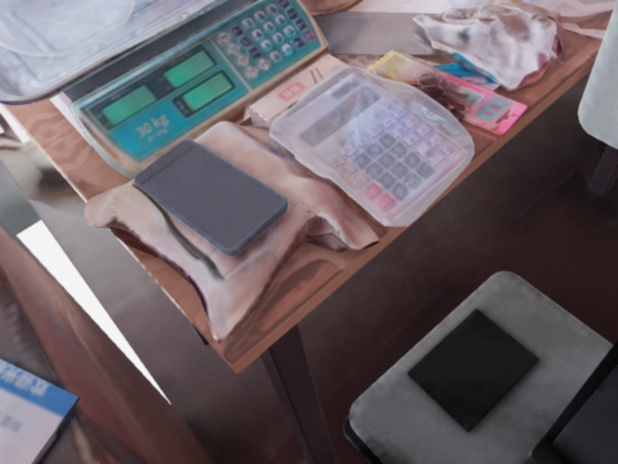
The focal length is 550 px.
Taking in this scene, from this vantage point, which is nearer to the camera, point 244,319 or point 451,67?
point 244,319

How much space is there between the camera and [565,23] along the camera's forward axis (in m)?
0.696

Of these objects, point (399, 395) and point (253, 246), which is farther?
point (399, 395)

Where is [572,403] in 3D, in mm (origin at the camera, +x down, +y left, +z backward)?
(232, -357, -751)

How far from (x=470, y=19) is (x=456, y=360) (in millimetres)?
634

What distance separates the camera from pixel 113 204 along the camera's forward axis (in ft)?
1.739

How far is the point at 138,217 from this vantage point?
1.680ft

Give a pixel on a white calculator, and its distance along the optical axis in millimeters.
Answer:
(331, 133), 576 millimeters

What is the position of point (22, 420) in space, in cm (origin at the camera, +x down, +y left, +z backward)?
(12.4, 18.9, -36.4)

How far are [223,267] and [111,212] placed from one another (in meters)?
0.140

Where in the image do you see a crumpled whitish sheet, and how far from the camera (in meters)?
[522, 47], 0.639 meters

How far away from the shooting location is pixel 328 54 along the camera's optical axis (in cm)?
67.3

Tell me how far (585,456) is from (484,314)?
1.136 feet

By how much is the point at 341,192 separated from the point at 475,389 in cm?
61.9

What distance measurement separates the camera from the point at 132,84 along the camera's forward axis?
23.71 inches

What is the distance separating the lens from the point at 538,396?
997 millimetres

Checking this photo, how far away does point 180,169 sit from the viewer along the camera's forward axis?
53.6cm

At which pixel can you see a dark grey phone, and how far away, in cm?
(210, 180), 51.7 cm

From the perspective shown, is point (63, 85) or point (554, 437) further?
point (554, 437)

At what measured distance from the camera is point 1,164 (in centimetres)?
182.2
